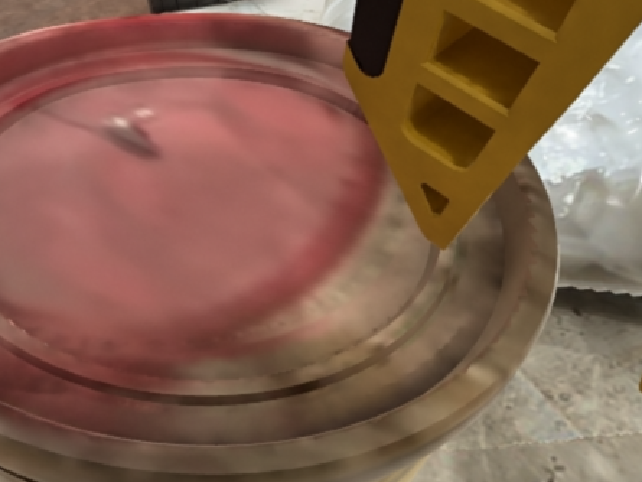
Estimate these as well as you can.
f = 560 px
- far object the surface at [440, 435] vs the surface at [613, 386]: the surface at [613, 386]
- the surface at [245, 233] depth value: 121 millimetres
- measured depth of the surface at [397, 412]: 85 millimetres
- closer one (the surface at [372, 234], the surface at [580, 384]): the surface at [372, 234]
